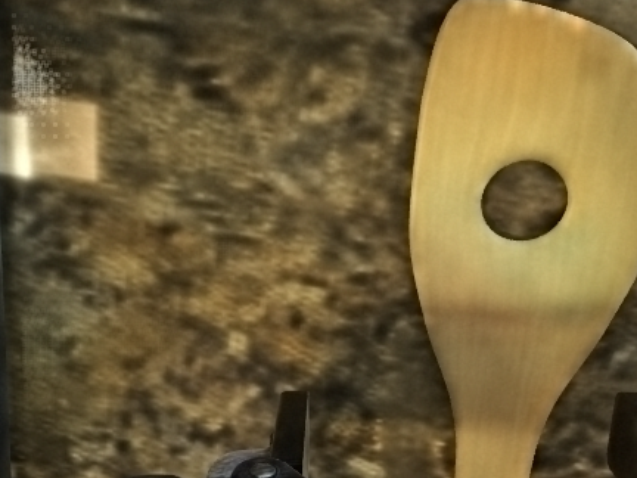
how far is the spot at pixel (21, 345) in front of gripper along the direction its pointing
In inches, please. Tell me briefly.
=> Roughly 0.2 inches ahead of the tips.
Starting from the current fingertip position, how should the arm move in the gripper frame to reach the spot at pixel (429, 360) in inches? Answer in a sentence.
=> The fingertips need to go 0.2 inches to the left, 0.4 inches up and 0.2 inches forward.
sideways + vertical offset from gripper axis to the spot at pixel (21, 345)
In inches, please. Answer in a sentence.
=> Shift 4.6 inches to the left and 0.6 inches up.
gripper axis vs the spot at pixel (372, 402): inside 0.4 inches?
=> no
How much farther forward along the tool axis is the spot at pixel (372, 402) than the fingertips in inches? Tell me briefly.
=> 0.3 inches or so.
